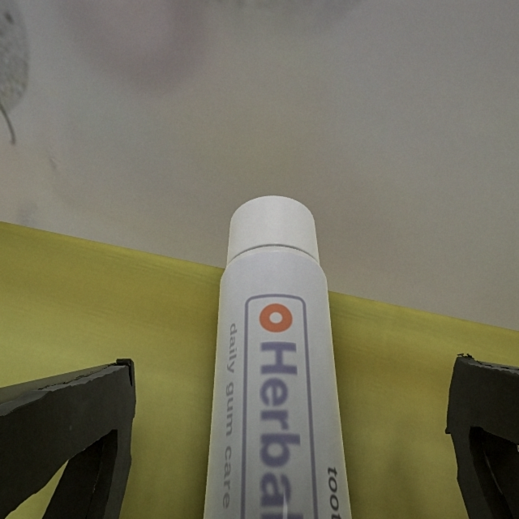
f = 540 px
> aim check on the surface at 225,288, tolerance 3.1 cm
Yes
> aim check on the surface at 252,56, tolerance 4 cm
No
> aim check on the surface at 152,277, tolerance 2 cm
No
> How far is the surface at 152,277 from me, looking through this camera (cm)?
16.4 cm
> camera to the surface at 252,56 distance pls
Give it in cm.
21.9 cm
